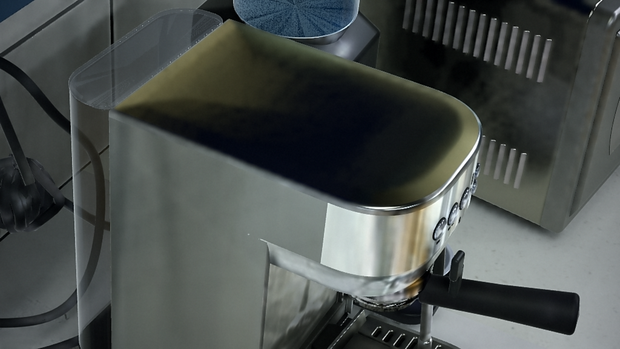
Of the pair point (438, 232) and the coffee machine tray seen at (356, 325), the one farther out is the coffee machine tray seen at (356, 325).
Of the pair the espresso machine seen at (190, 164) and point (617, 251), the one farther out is point (617, 251).
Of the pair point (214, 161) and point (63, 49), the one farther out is point (63, 49).
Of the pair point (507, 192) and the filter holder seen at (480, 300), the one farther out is point (507, 192).
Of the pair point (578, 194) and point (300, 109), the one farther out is point (578, 194).
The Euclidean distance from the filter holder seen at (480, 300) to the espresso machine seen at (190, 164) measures 23.4 cm.
